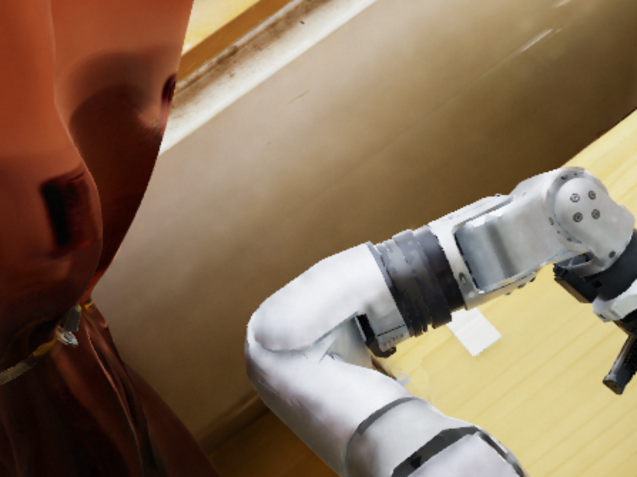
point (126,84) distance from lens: 1.67 m
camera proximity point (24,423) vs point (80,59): point (80,59)
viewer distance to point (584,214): 1.71 m
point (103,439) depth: 2.05 m
